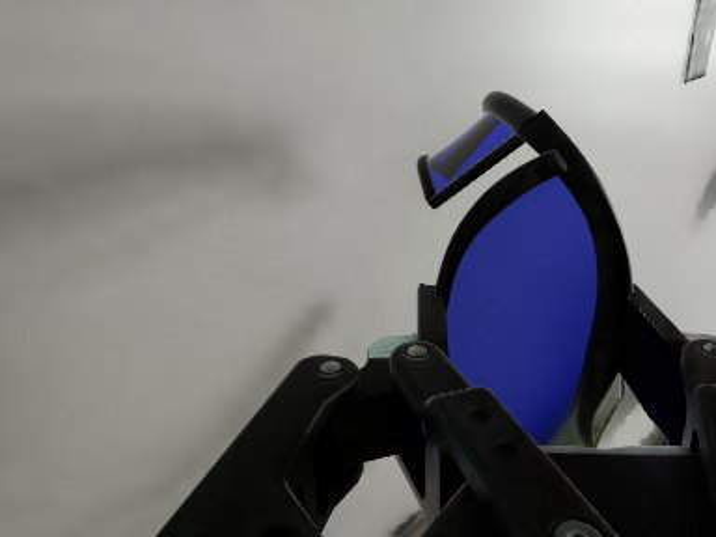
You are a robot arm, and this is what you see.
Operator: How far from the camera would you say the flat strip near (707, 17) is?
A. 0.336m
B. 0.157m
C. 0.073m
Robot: A
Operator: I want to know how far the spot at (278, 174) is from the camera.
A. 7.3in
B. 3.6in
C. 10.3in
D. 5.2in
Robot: A
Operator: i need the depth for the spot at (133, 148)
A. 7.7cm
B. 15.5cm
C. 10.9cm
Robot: B
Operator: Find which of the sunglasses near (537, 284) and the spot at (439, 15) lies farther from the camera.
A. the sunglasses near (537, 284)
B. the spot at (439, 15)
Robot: B
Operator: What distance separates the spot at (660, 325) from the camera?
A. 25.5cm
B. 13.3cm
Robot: B
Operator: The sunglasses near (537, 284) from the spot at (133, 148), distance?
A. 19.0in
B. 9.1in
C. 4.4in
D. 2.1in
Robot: C
